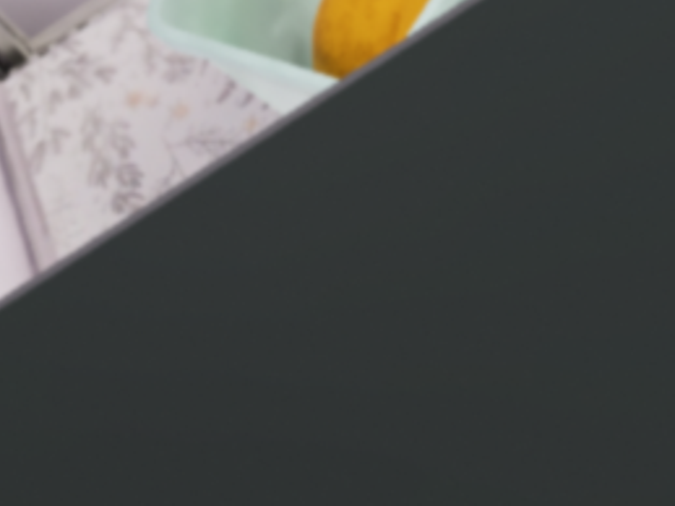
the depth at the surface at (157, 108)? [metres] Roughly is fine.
4.2
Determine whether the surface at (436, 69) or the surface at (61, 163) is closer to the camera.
surface at (436, 69)
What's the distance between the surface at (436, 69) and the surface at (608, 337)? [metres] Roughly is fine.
0.2
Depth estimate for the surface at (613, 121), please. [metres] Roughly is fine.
2.8
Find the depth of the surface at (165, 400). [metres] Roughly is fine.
2.8
